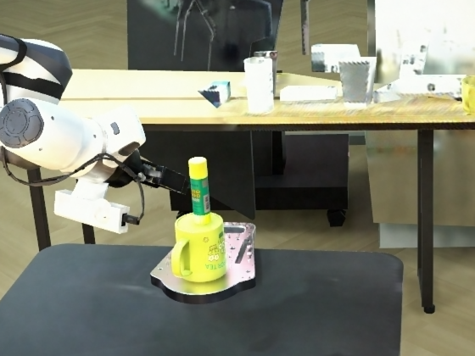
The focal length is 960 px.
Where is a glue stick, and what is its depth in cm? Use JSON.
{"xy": [200, 205], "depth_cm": 164.4}
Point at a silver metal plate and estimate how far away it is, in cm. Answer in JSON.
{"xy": [172, 286], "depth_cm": 166.0}
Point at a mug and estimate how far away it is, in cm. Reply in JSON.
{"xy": [191, 256], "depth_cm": 164.9}
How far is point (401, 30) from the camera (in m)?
3.066
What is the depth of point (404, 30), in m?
3.066
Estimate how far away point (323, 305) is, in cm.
160.7
